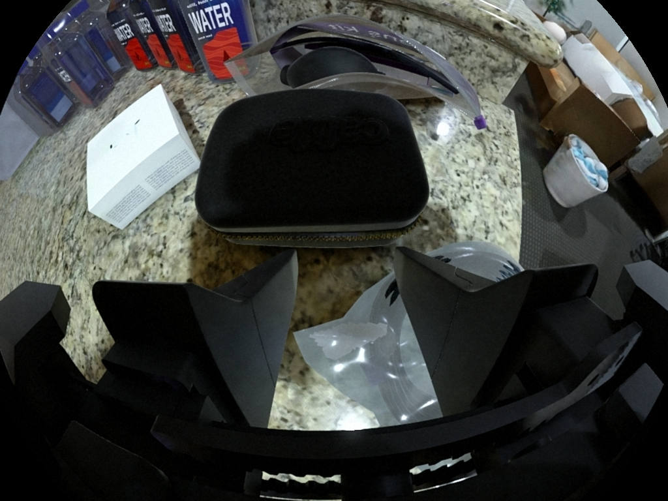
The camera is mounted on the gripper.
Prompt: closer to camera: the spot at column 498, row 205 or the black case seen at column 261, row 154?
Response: The black case seen at column 261, row 154, I think.

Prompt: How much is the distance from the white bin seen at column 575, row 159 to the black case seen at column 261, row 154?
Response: Approximately 166.8cm.

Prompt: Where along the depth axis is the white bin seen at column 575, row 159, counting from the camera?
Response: 87.8cm or so.

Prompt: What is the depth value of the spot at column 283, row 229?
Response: Maybe 12.7cm.

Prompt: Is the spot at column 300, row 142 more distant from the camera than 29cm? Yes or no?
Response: No

